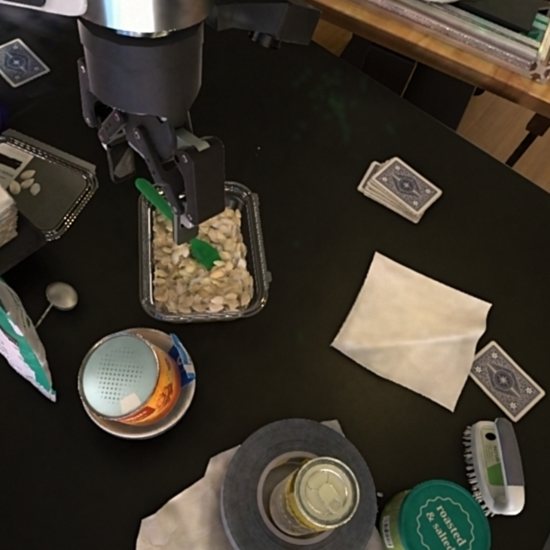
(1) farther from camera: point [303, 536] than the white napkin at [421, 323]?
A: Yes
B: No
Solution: B
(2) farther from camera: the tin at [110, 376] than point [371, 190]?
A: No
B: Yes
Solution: A
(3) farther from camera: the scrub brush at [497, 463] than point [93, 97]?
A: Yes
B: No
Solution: A
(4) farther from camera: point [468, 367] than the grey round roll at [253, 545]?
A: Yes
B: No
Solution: A
